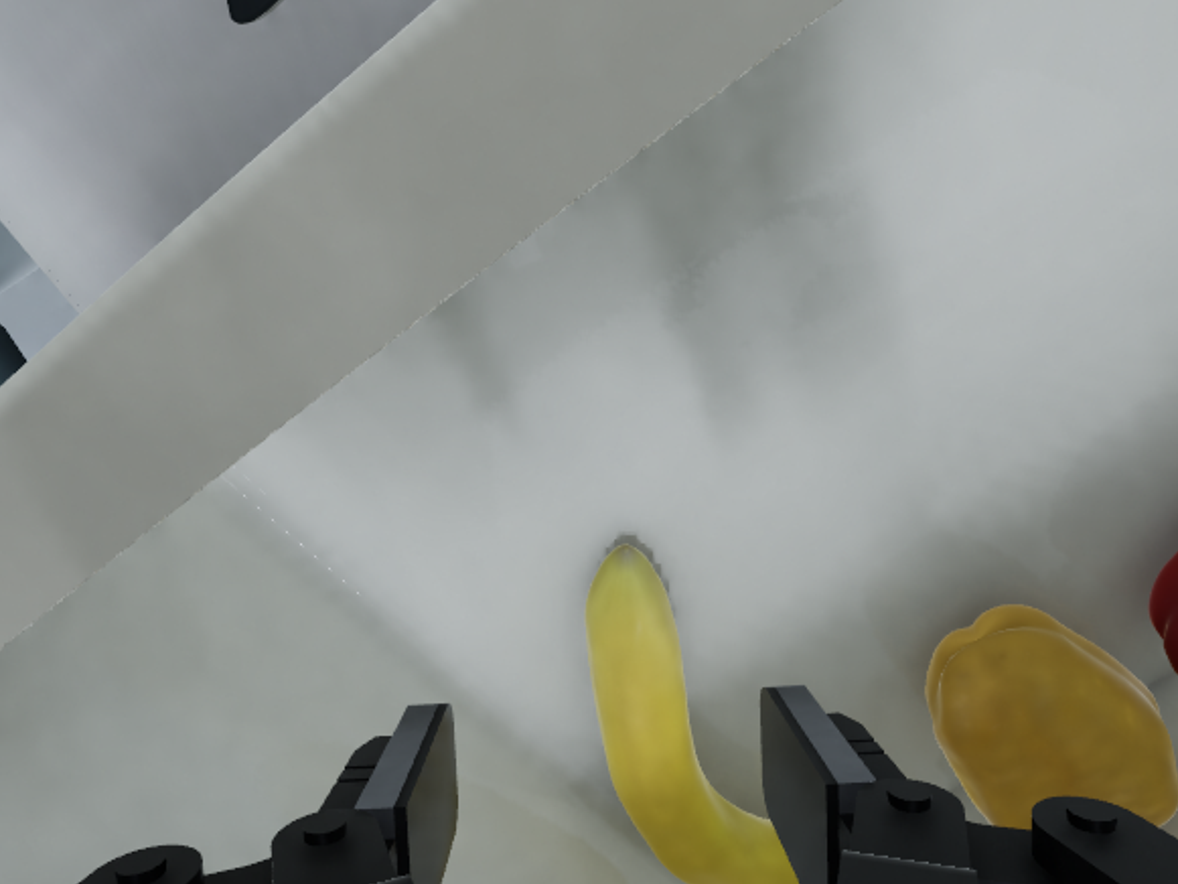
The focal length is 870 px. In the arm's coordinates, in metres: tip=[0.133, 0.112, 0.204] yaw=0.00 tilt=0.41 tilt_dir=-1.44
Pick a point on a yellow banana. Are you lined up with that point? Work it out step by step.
Yellow banana: pixel (631, 682)
Spot straight below the gripper: (559, 396)
Offset right in the picture ≈ 0.017 m
Offset up in the picture ≈ -0.092 m
Picture right, in the arm's axes = (cos(yaw), sin(yaw)) = (cos(0.00), sin(0.00)) = (1.000, 0.000)
Picture up, in the arm's axes = (-sin(yaw), cos(yaw)) = (0.000, 1.000)
Move = offset right × picture right + offset up × picture up = 0.017 × (1.000, 0.000) + (-0.092) × (0.000, 1.000) = (0.017, -0.092) m
Goal = tip + move = (0.133, 0.112) + (0.017, -0.092) = (0.150, 0.020) m
Length of the move = √(0.017² + (-0.092)²) = 0.094 m
Lined up (within 0.02 m)? 0.094 ≥ 0.02, so no
